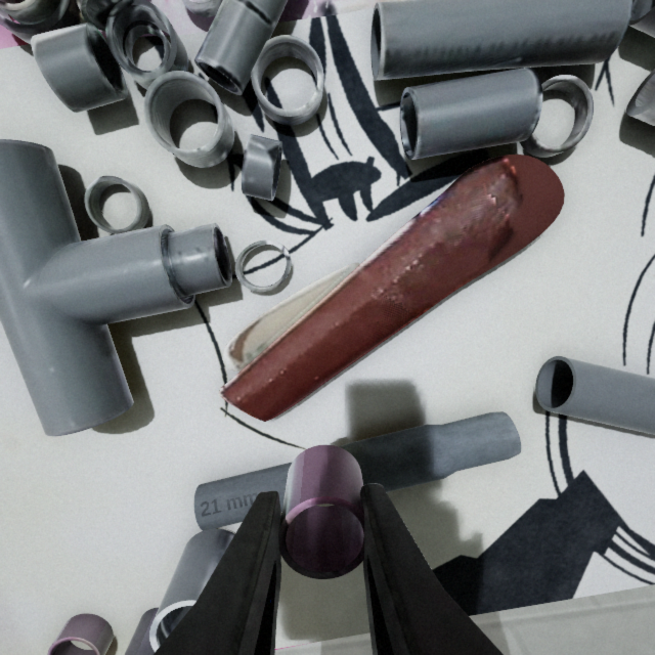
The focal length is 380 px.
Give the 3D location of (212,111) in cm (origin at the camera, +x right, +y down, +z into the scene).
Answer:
(-4.8, -9.1, 15.8)

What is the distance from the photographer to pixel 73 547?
19.8cm

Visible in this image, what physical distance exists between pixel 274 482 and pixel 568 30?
215 millimetres

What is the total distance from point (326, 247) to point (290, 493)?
0.109 metres

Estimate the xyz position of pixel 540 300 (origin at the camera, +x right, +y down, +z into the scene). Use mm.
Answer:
(102, -13, 181)

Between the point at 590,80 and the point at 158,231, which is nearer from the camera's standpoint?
the point at 158,231

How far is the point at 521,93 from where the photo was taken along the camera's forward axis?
0.138 m

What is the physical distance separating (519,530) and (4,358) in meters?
0.276

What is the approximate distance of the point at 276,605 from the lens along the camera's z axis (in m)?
0.085

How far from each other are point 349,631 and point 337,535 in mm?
164

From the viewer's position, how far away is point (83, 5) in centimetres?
13.2

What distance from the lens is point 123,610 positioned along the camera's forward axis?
0.207 m

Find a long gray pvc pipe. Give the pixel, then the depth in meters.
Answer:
(415,452), 0.170 meters

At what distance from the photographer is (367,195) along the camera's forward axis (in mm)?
168

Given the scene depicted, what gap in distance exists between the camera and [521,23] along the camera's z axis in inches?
5.32

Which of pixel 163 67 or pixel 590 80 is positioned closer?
pixel 163 67

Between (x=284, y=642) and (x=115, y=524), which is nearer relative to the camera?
(x=115, y=524)

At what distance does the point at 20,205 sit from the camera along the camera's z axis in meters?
0.134
